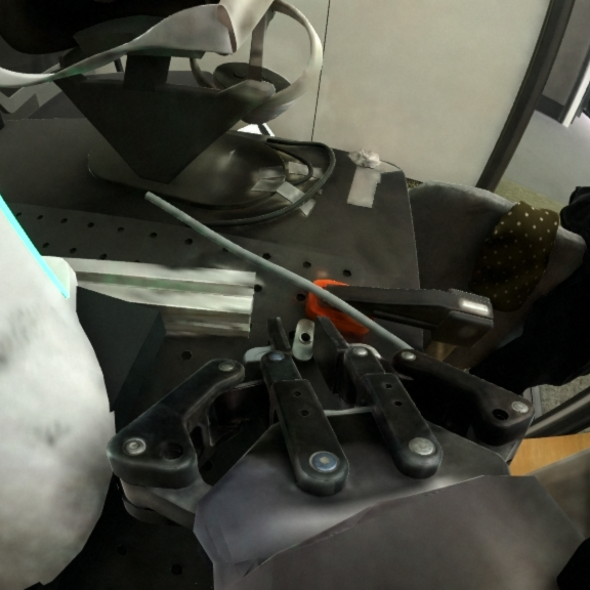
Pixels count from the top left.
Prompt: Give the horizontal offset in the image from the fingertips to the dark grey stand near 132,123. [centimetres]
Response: left by 10.2cm

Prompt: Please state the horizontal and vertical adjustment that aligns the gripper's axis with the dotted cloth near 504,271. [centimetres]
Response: right by 28.8cm; down by 1.2cm

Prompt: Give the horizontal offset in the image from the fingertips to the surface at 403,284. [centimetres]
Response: right by 8.3cm

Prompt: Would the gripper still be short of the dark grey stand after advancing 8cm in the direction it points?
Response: yes

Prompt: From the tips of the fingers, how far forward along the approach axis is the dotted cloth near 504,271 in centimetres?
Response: 16.1cm

